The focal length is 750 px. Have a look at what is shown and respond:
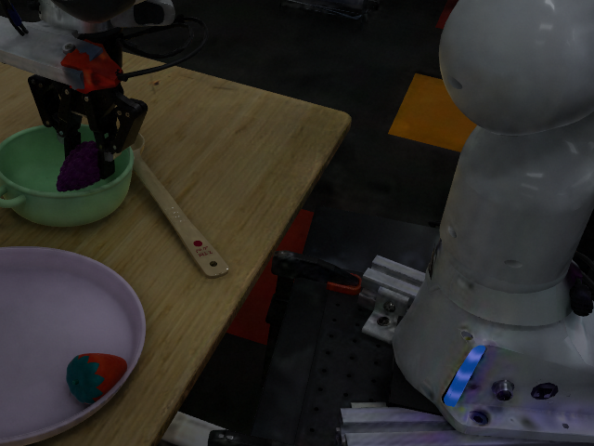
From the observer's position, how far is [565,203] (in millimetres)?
548

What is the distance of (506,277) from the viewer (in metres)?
0.59

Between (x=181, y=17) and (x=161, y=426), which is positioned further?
(x=181, y=17)

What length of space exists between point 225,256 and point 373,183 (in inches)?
68.46

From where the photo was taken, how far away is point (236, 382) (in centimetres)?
176.2

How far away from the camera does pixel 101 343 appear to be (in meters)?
0.71

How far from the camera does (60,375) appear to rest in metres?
0.67

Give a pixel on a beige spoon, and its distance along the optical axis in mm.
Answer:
(200, 249), 830 mm

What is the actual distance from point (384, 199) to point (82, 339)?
6.016ft

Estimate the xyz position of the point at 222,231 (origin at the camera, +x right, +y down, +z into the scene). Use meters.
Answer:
(-0.087, 0.010, 0.875)

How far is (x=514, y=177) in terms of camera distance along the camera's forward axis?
55.2 cm

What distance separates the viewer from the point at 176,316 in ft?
2.47

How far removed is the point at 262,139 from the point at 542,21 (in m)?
0.67

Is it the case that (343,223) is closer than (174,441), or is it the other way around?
(343,223)

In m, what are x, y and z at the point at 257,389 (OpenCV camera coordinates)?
(-0.092, 0.389, 1.751)

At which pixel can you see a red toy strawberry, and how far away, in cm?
(86, 388), 63.1 cm

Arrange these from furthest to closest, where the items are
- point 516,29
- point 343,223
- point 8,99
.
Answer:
1. point 8,99
2. point 343,223
3. point 516,29

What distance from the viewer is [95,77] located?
2.203 feet

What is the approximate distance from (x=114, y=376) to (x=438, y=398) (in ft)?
0.92

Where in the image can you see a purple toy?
[83,173]
